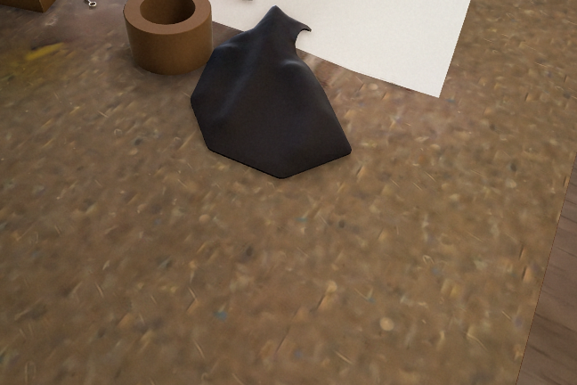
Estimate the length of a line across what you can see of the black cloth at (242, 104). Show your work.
True span ≈ 12.6 cm
Edge pixels: (197, 121), (316, 78)
Span in the image = √((316 - 197)² + (121 - 78)²) = 127 px
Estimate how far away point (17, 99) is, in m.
0.462
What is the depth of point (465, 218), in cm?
39.4
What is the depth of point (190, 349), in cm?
32.4
